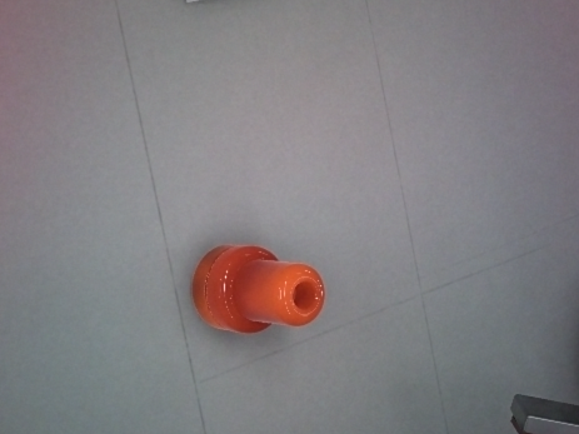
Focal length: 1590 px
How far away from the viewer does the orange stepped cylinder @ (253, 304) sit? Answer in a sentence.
The photo places the orange stepped cylinder @ (253, 304) at a depth of 18 in.
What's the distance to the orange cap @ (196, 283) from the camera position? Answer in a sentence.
From the viewpoint of this photo, the orange cap @ (196, 283) is 18 in away.
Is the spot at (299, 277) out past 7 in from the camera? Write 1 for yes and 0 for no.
1
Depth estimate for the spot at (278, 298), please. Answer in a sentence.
Along the camera's viewing axis, the spot at (278, 298) is 17 in out.
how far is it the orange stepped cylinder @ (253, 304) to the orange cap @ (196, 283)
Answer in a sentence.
Measured in 3D, the distance from the orange stepped cylinder @ (253, 304) to the orange cap @ (196, 283) is 1 in.
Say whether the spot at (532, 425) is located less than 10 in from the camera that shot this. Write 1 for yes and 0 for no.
0
